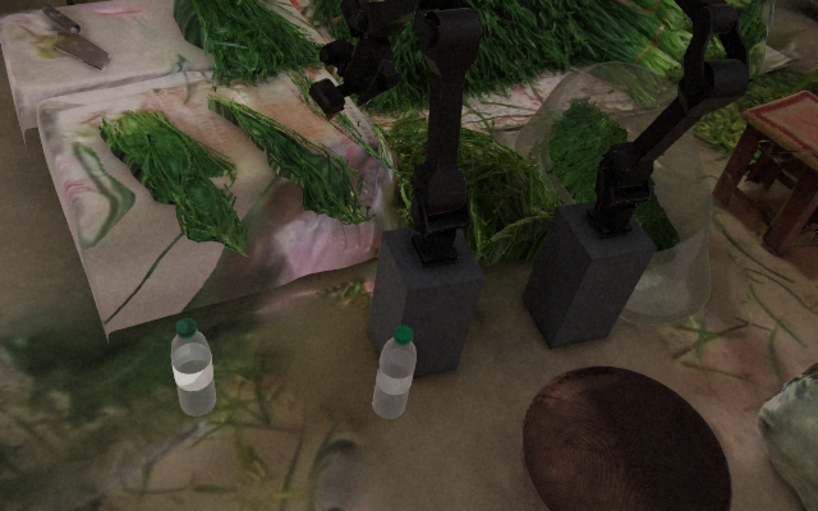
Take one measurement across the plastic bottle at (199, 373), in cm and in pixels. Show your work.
Real size ≈ 6.1 cm
Edge pixels: (175, 377), (213, 371)
Size in the image = √((213 − 175)² + (377 − 371)²) = 38 px
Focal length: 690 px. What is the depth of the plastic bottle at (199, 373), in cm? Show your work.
Distance from the camera = focal length × real size / size in the image = 690 × 6.1 / 38 = 110.8 cm
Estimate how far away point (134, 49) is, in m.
1.490
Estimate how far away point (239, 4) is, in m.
1.592
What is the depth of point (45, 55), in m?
1.430
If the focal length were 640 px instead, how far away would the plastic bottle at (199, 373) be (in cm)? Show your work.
Distance from the camera = focal length × real size / size in the image = 640 × 6.1 / 38 = 102.7 cm
